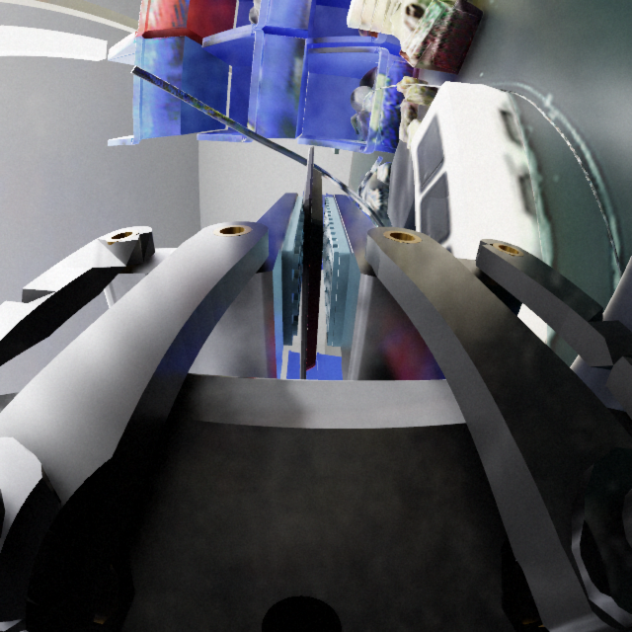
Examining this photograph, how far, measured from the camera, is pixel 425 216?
188 millimetres

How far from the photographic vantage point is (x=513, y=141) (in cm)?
13.4

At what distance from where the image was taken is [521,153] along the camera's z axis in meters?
0.133

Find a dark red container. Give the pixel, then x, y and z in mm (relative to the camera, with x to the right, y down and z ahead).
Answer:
[427, 59], at (96, -221, 191)

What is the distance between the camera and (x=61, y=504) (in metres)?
0.009

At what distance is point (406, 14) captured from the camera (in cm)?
16.9

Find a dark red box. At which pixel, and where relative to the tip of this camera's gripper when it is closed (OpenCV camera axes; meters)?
(450, 34), offset (0.111, -0.198, 0.052)

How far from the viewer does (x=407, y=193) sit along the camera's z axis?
302mm

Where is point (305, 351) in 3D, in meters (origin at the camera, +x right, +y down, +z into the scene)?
(-0.004, 0.014, 0.126)

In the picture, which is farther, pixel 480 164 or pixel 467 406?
pixel 480 164

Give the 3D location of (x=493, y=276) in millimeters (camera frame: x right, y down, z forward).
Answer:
(28, -6, 44)

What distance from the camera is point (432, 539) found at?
14mm

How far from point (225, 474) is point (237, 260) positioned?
24 millimetres

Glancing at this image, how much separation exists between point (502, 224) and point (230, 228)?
141 millimetres

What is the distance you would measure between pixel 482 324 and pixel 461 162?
0.154 m

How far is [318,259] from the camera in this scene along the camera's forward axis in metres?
0.109

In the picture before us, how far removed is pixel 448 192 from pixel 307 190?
97 mm

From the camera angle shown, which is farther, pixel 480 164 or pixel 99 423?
pixel 480 164

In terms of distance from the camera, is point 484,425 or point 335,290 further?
point 335,290
